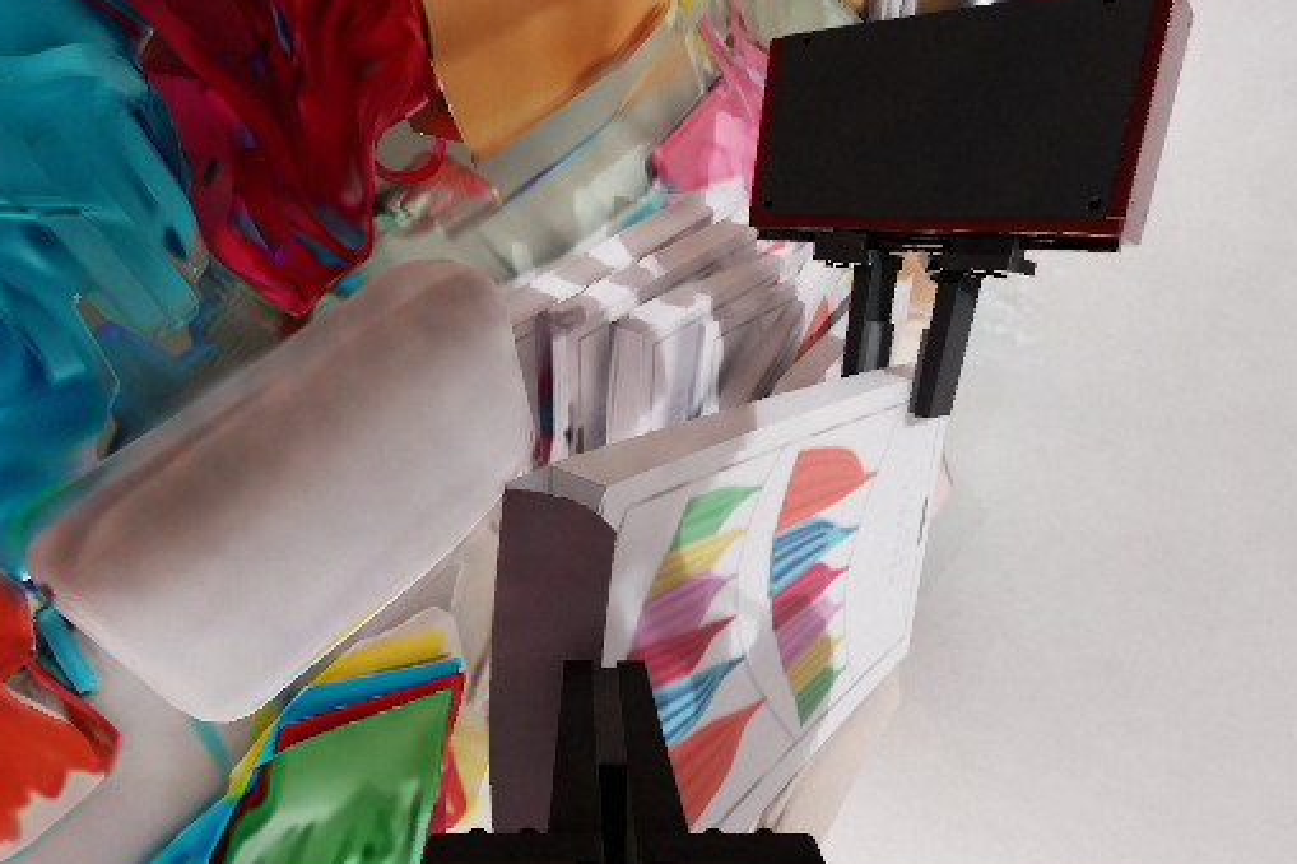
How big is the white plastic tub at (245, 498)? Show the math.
Real size ≈ 19.3 cm
Edges: (95, 642), (516, 354)
Apparent size = √((516 - 95)² + (642 - 354)²) = 510 px
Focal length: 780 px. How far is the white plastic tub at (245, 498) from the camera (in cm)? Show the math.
Depth = focal length × real size / apparent size = 780 × 19.3 / 510 = 29.5 cm
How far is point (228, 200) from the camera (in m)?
0.265
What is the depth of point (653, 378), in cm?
39.9
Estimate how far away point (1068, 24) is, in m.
0.276
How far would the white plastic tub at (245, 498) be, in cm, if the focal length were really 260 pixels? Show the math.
Depth = focal length × real size / apparent size = 260 × 19.3 / 510 = 9.8 cm
